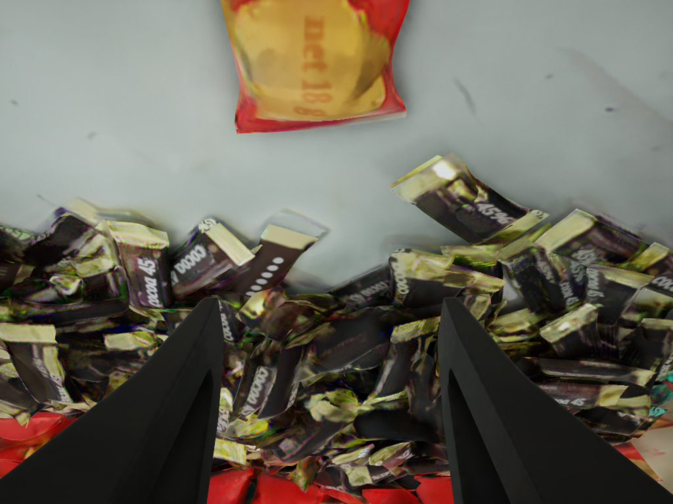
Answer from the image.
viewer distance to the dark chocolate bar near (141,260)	12 in
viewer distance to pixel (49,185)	11 in
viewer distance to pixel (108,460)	4 in
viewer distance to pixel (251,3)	8 in
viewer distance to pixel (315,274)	13 in
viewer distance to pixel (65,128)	10 in
